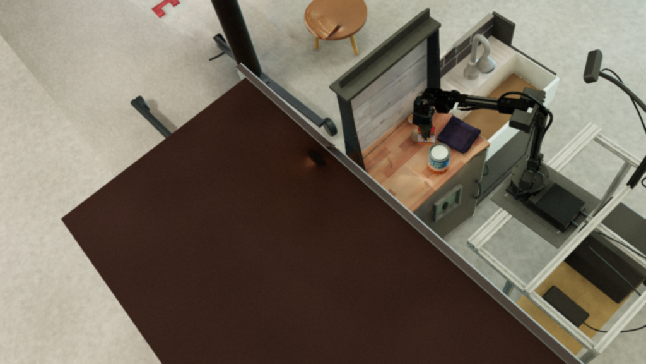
**Question:** Would the dark purple towel make it through a 20 cm-wide passage?
**Answer:** yep

**Question:** Find the depth of the stool.
**Answer:** 259 cm

**Question:** Please estimate how far the soup can at (438, 152) lies from the dark purple towel at (463, 134).
**Answer:** 15 cm

**Question:** What's the range from the camera to the soup can?
**Answer:** 168 cm

